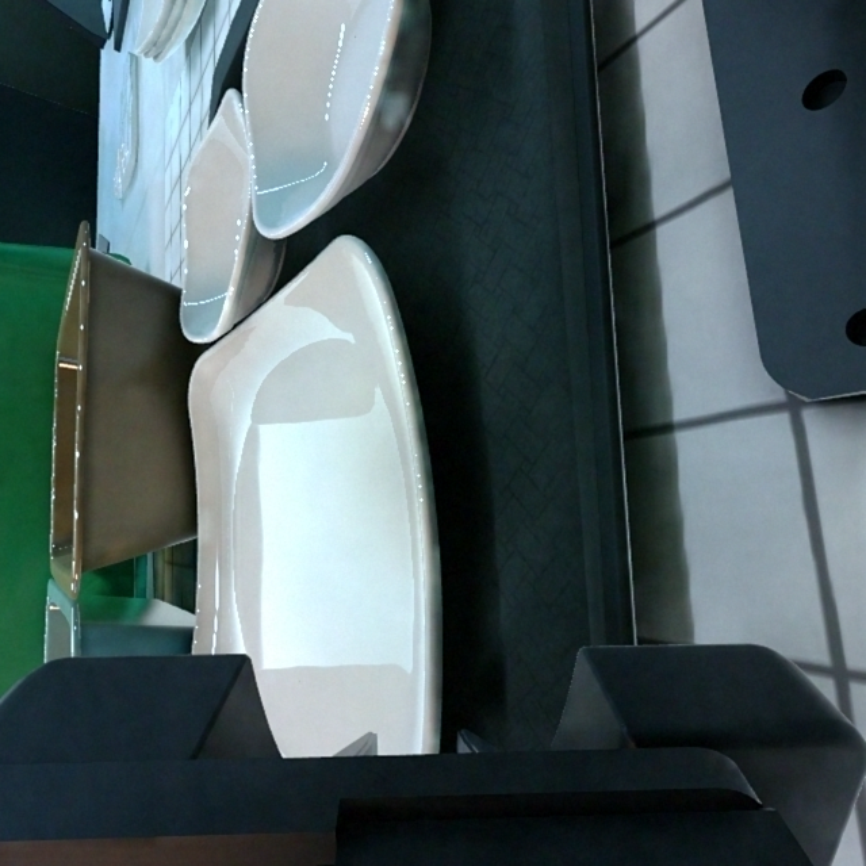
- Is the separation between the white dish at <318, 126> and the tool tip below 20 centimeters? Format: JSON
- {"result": false}
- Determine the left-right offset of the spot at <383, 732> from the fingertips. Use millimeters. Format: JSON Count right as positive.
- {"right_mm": -12}
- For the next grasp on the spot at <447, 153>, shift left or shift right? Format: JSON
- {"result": "right"}
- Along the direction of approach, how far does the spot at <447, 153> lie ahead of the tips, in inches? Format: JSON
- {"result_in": 3.4}
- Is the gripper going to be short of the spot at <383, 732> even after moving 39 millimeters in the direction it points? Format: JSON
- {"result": false}
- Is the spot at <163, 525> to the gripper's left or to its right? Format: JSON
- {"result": "left"}
